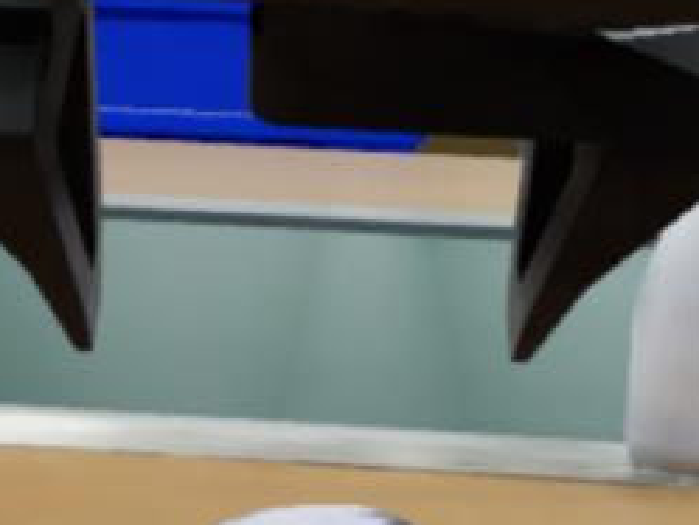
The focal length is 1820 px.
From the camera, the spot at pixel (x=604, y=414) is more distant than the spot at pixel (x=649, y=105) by 28.7 centimeters.
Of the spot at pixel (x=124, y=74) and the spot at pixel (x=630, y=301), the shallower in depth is the spot at pixel (x=630, y=301).
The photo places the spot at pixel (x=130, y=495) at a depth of 42.0 centimeters.
